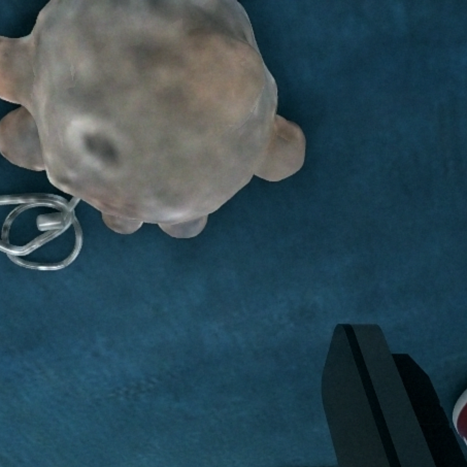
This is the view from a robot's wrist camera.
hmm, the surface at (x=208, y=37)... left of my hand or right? right
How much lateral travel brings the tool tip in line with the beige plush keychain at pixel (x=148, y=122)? 0.8 cm right
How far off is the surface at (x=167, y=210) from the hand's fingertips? 3.6 cm
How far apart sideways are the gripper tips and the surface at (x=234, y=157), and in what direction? 2.7 cm right
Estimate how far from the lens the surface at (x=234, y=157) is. 13.7 cm
